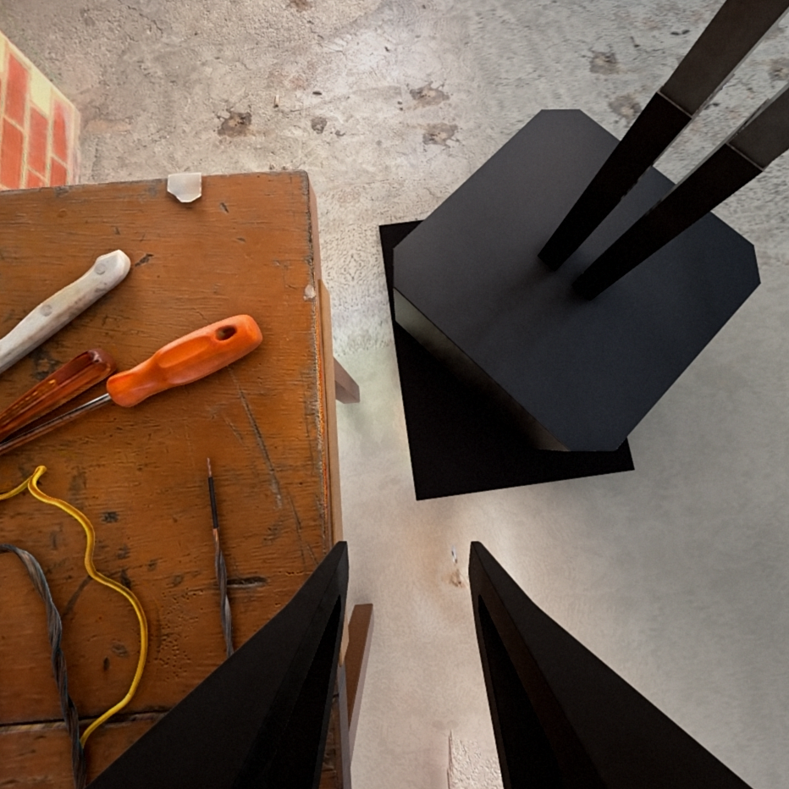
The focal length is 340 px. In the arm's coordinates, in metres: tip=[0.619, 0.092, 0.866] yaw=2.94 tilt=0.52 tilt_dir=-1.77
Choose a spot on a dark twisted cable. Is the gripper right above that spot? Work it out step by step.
Dark twisted cable: at (81, 768)
Spot straight below the gripper: (405, 453)
Error right in the picture: about -0.178 m
Error up in the picture: about -0.138 m
Picture right, in the arm's axes = (cos(yaw), sin(yaw)) = (cos(2.94), sin(2.94)) = (-0.980, 0.200)
Picture up, in the arm's axes = (-sin(yaw), cos(yaw)) = (-0.200, -0.980)
Move = error right * picture right + error up * picture up = -0.178 * (-0.980, 0.200) + (-0.138) * (-0.200, -0.980) = (0.202, 0.100) m
Goal = tip + move = (0.619, 0.092) + (0.202, 0.100) = (0.821, 0.192) m
Distance to move = sqrt(0.202^2 + 0.100^2) = 0.225 m
Lined up (within 0.02 m)? 0.225 >= 0.02, so no
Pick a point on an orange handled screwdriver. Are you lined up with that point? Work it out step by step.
Orange handled screwdriver: at (207, 354)
Spot straight below the gripper: (405, 453)
Error right in the picture: about -0.118 m
Error up in the picture: about 0.088 m
Picture right, in the arm's axes = (cos(yaw), sin(yaw)) = (cos(2.94), sin(2.94)) = (-0.980, 0.200)
Picture up, in the arm's axes = (-sin(yaw), cos(yaw)) = (-0.200, -0.980)
Move = error right * picture right + error up * picture up = -0.118 * (-0.980, 0.200) + 0.088 * (-0.200, -0.980) = (0.098, -0.110) m
Goal = tip + move = (0.619, 0.092) + (0.098, -0.110) = (0.717, -0.018) m
Distance to move = sqrt(0.098^2 + (-0.110)^2) = 0.147 m
Lined up (within 0.02 m)? 0.147 >= 0.02, so no
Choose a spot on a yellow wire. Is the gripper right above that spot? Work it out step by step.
Yellow wire: at (142, 658)
Spot straight below the gripper: (405, 453)
Error right in the picture: about -0.152 m
Error up in the picture: about -0.086 m
Picture right, in the arm's axes = (cos(yaw), sin(yaw)) = (cos(2.94), sin(2.94)) = (-0.980, 0.200)
Picture up, in the arm's axes = (-sin(yaw), cos(yaw)) = (-0.200, -0.980)
Move = error right * picture right + error up * picture up = -0.152 * (-0.980, 0.200) + (-0.086) * (-0.200, -0.980) = (0.166, 0.054) m
Goal = tip + move = (0.619, 0.092) + (0.166, 0.054) = (0.785, 0.146) m
Distance to move = sqrt(0.166^2 + 0.054^2) = 0.175 m
Lined up (within 0.02 m)? 0.175 >= 0.02, so no
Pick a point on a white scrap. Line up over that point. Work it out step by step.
White scrap: at (191, 190)
Spot straight below the gripper: (405, 453)
Error right in the picture: about -0.152 m
Error up in the picture: about 0.214 m
Picture right, in the arm's axes = (cos(yaw), sin(yaw)) = (cos(2.94), sin(2.94)) = (-0.980, 0.200)
Picture up, in the arm's axes = (-sin(yaw), cos(yaw)) = (-0.200, -0.980)
Move = error right * picture right + error up * picture up = -0.152 * (-0.980, 0.200) + 0.214 * (-0.200, -0.980) = (0.106, -0.240) m
Goal = tip + move = (0.619, 0.092) + (0.106, -0.240) = (0.725, -0.148) m
Distance to move = sqrt(0.106^2 + (-0.240)^2) = 0.262 m
Lined up to begin with (within 0.02 m)? 0.262 >= 0.02, so no
